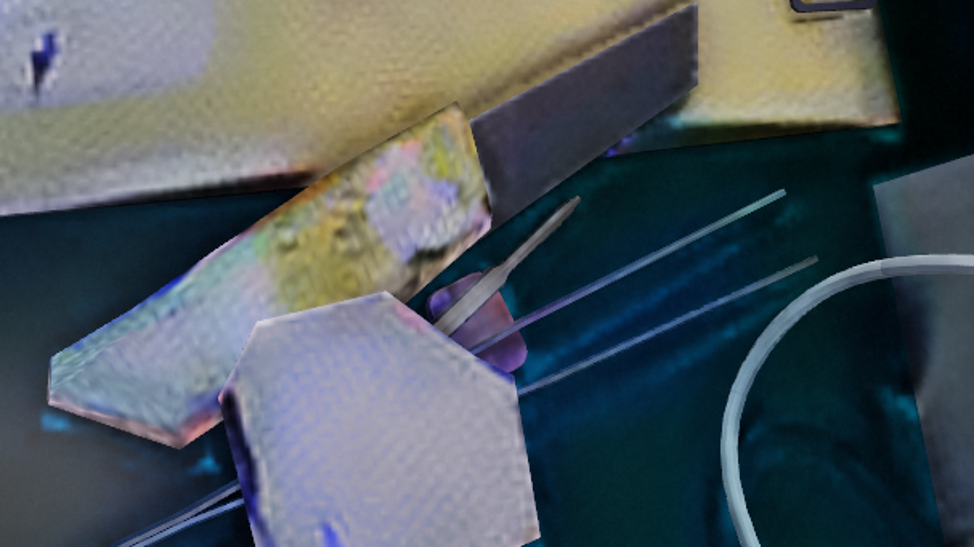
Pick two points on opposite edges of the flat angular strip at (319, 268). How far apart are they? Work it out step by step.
Real span ≈ 12.1 cm
Edges: (92, 420), (697, 18)
Span in pixels = sqrt((697 - 92)^2 + (420 - 18)^2) = 726 px
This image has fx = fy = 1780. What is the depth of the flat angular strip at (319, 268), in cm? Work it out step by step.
Depth = focal length * real span / span in pixels = 1780 * 12.1 / 726 = 29.7 cm
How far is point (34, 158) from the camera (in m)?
0.273
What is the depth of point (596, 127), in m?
0.294
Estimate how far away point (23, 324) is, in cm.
26.8
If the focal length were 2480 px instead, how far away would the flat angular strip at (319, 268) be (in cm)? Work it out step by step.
Depth = focal length * real span / span in pixels = 2480 * 12.1 / 726 = 41.3 cm
